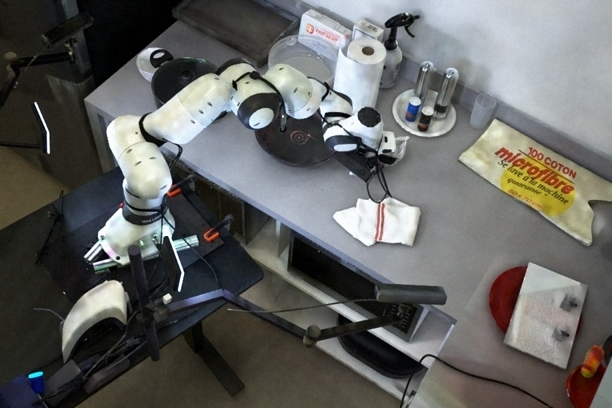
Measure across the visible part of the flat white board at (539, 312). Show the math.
Actual span ≈ 18.9 cm
Edge pixels: (515, 305), (577, 325)
Span in the image = √((577 − 515)² + (325 − 305)²) = 65 px
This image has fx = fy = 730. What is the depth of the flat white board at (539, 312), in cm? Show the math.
Depth = focal length × actual span ÷ span in the image = 730 × 18.9 ÷ 65 = 212.3 cm
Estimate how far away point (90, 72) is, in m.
2.627
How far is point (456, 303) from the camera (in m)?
2.231
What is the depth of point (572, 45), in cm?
227.5
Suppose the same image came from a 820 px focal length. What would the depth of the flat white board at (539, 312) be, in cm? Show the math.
Depth = focal length × actual span ÷ span in the image = 820 × 18.9 ÷ 65 = 238.4 cm
